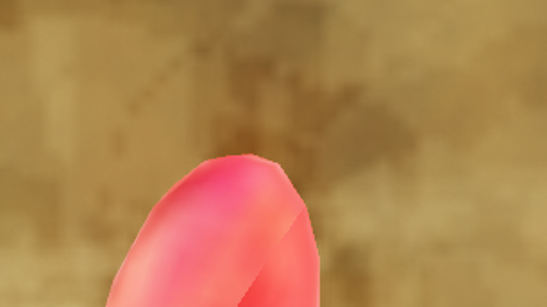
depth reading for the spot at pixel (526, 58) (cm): 17.2
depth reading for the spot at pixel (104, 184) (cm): 17.9
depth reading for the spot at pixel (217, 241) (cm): 9.1
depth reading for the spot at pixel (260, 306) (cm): 8.8
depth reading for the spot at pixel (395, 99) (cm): 17.4
